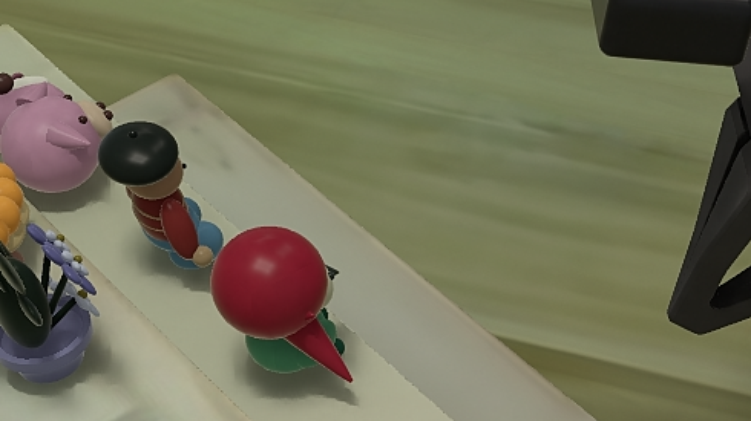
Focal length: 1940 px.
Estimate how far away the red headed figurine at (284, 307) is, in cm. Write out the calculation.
True span: about 3.3 cm
Opposite edges: (222, 316), (329, 301)
Span in pixels = sqrt((329 - 222)^2 + (316 - 301)^2) = 108 px
Distance = focal length * true span / span in pixels = 1940 * 3.3 / 108 = 59.3 cm
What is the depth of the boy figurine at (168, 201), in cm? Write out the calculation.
True span: about 5.2 cm
Opposite edges: (119, 125), (209, 263)
Span in pixels = sqrt((209 - 119)^2 + (263 - 125)^2) = 165 px
Distance = focal length * true span / span in pixels = 1940 * 5.2 / 165 = 61.1 cm
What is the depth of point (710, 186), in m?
0.609
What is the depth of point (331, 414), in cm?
59.3
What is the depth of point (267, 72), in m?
0.898
